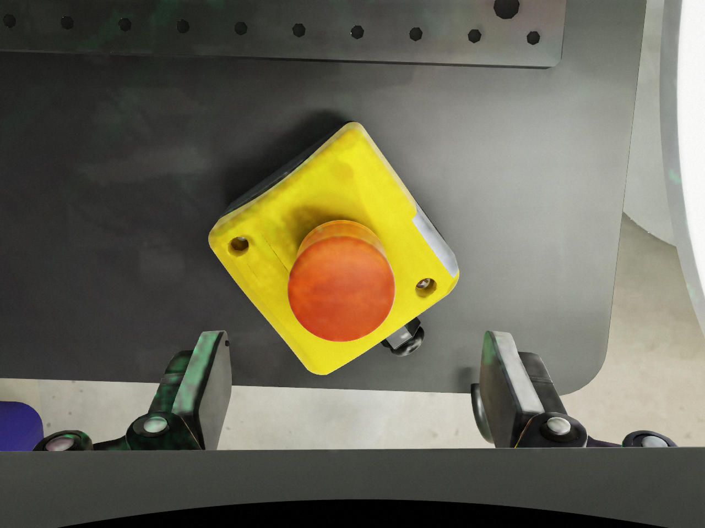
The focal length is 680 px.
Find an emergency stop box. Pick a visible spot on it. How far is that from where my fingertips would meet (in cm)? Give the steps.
Where the fingertips would meet: at (355, 344), depth: about 19.7 cm
Emergency stop box: at (318, 260), depth: about 22.3 cm
Forward = object depth - fingertip depth = 22.3 - 19.7 = 2.6 cm
Right of the fingertips: about -1.2 cm
Down from the fingertips: about -2.5 cm
Distance = sqrt(forward^2 + right^2 + down^2) = sqrt(2.6^2 + (-1.2)^2 + (-2.5)^2) = 3.8 cm
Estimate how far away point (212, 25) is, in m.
0.29
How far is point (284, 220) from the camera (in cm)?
26.4
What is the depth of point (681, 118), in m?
0.39
